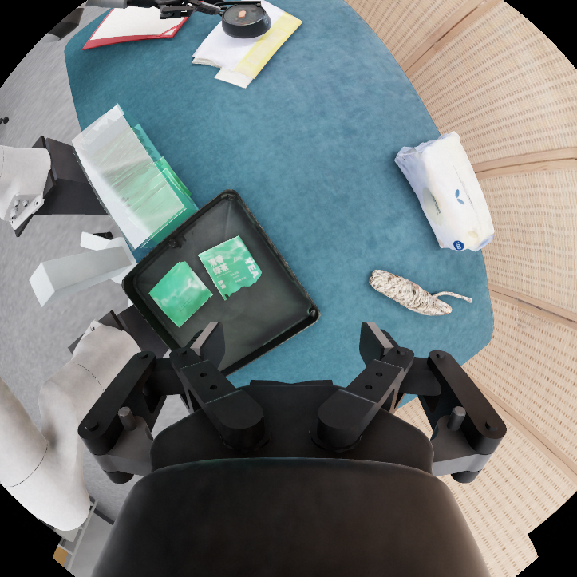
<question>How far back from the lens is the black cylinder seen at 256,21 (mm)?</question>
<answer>The camera is 248 mm from the black cylinder seen at 256,21.</answer>
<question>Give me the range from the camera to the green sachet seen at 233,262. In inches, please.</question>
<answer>Looks like 16.5 in.</answer>
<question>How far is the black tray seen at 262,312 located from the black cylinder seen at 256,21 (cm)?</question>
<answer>I get 54.9 cm.</answer>
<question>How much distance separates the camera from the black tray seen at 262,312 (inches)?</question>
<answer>Looks like 17.9 in.</answer>
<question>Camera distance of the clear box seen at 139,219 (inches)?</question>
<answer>Estimated at 12.0 in.</answer>
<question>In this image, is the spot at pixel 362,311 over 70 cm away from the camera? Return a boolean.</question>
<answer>False</answer>
